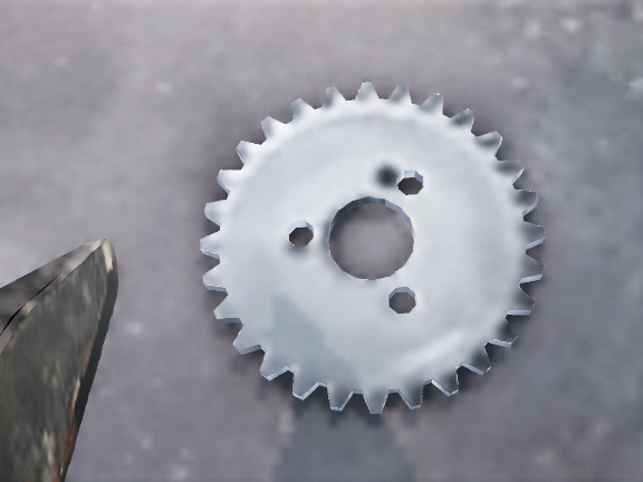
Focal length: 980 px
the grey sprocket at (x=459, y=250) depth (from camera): 7.0 inches
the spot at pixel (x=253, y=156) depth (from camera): 7.3 inches
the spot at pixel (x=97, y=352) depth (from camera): 4.8 inches
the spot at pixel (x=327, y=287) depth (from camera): 7.0 inches
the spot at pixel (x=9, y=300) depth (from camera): 4.1 inches
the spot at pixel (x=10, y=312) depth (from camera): 3.9 inches
